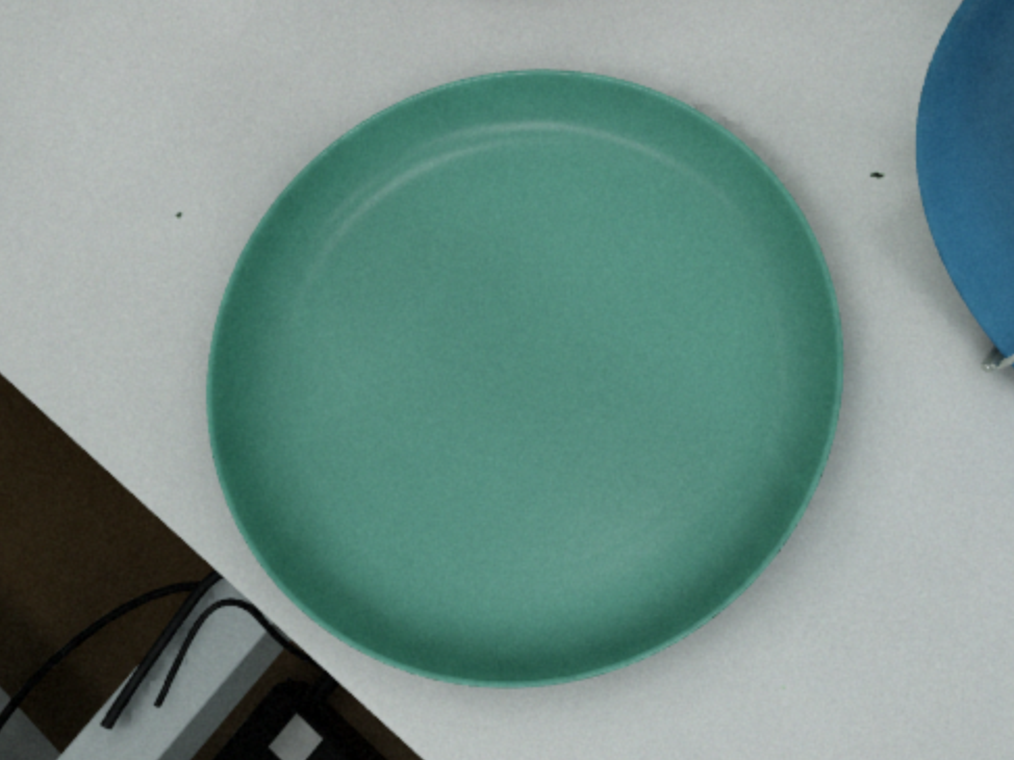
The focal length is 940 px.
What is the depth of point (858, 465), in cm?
29.1
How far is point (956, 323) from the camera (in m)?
0.30
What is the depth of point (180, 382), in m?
0.33
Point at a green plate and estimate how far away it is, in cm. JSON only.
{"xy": [529, 434], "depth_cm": 30.1}
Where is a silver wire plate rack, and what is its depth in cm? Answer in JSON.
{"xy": [987, 363], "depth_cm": 28.9}
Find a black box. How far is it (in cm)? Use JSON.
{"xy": [292, 748], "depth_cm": 44.3}
